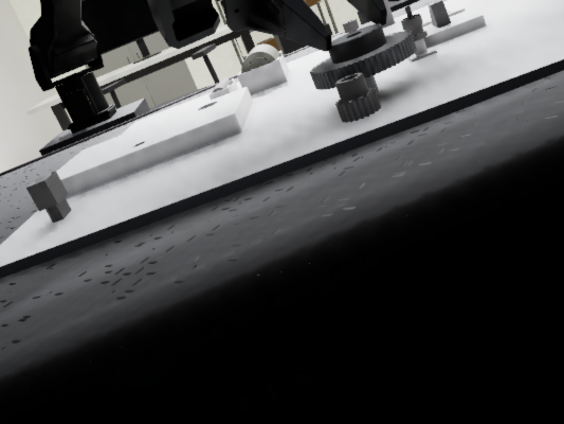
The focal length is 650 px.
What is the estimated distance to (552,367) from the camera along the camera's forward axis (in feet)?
0.808

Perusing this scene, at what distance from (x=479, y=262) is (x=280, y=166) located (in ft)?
0.410

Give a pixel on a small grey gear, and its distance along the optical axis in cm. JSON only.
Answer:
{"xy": [350, 96], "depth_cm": 34.2}

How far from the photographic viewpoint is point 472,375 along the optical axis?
0.242 m

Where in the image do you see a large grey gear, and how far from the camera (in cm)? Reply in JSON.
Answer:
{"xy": [362, 48], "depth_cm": 36.1}

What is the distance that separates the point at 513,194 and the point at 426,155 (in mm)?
48

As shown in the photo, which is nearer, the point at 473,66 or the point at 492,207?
the point at 492,207

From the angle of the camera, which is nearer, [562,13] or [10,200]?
[562,13]

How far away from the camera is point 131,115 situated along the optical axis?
0.896m

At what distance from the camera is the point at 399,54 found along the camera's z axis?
35.5 centimetres

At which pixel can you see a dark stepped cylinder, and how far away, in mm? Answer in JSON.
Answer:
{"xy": [418, 30], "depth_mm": 427}

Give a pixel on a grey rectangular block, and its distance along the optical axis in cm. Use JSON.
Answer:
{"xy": [44, 186], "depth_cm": 38.6}

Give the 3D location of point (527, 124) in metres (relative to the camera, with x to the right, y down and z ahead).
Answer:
(0.096, -0.034, 0.251)

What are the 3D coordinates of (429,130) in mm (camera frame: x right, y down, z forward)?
(67, -37, 295)

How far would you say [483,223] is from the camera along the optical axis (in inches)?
8.86

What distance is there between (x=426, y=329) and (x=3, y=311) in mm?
188

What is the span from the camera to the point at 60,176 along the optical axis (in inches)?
18.16

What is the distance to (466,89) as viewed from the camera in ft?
1.041

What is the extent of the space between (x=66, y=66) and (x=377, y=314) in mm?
774

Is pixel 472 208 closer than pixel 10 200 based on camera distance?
Yes

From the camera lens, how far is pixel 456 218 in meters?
0.223

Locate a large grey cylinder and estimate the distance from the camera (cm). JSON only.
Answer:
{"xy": [257, 54], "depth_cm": 55.7}
